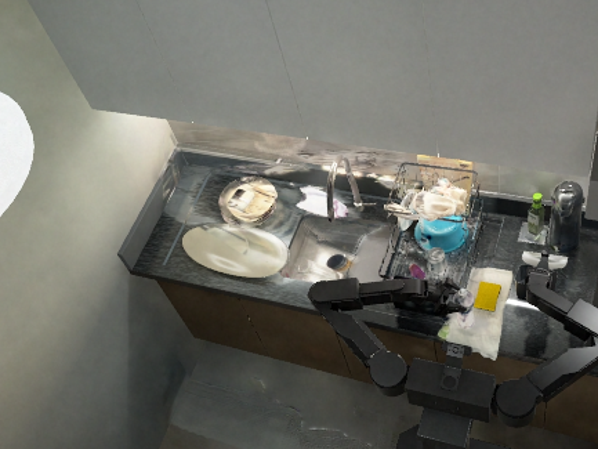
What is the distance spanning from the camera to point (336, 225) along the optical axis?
3268 millimetres

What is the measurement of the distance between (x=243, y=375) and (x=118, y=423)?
2.442 ft

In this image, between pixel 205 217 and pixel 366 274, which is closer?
pixel 366 274

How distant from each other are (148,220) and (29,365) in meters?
0.837

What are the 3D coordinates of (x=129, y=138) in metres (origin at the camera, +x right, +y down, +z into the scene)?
(-0.702, -0.354, 3.135)

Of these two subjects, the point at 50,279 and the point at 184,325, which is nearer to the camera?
the point at 50,279

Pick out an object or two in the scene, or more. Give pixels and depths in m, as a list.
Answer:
- round plate (250,213): 3.228 m
- cream dish (261,250): 3.138 m
- black thermos flask (562,223): 2.722 m
- steel tap (343,158): 2.876 m
- white rag (314,205): 3.237 m

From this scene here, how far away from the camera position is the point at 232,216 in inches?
127.28

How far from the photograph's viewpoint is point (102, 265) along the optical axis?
3086 millimetres

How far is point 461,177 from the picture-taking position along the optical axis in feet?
9.467

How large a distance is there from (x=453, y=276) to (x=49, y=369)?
1.572 metres

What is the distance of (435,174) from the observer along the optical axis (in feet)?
9.615

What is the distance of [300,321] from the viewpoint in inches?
128.01

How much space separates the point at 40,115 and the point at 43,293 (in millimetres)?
647

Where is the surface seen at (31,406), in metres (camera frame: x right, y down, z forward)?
(-0.989, 0.673, 2.790)

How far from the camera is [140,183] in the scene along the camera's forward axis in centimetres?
325.5

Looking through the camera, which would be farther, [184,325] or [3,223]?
[184,325]

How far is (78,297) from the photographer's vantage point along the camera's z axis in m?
2.962
